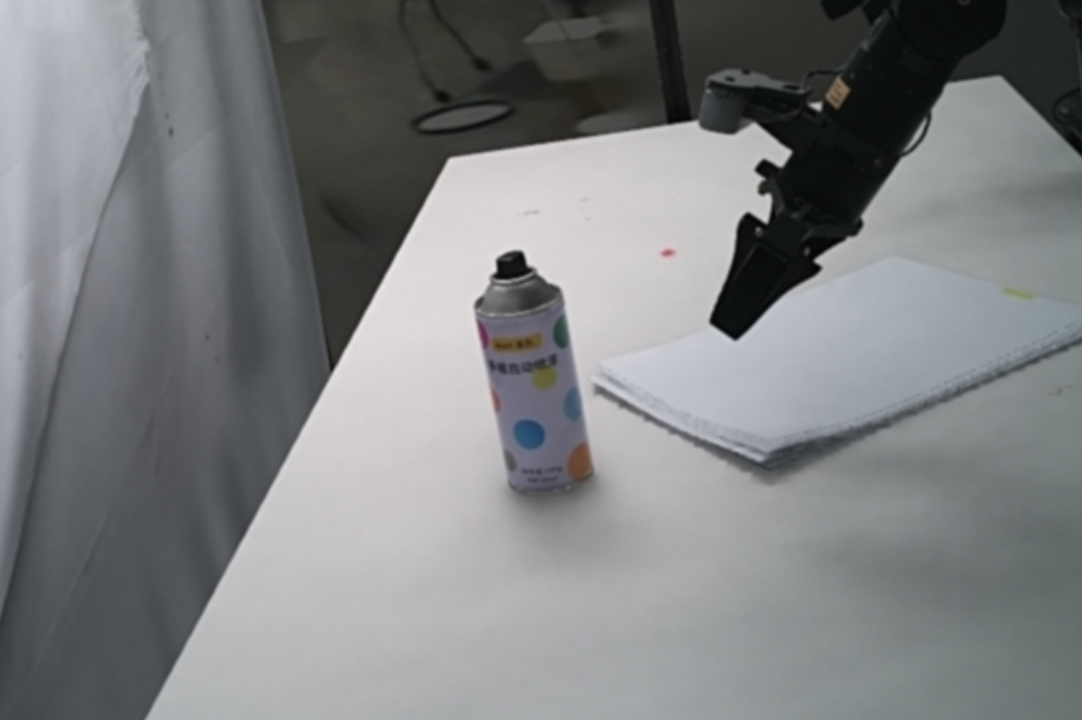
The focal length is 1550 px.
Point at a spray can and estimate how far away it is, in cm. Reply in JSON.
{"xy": [546, 421], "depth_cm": 101.1}
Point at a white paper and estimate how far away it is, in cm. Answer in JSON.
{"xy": [714, 382], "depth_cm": 113.2}
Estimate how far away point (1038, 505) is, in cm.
90.3
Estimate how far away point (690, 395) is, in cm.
111.7
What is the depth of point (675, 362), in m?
1.178
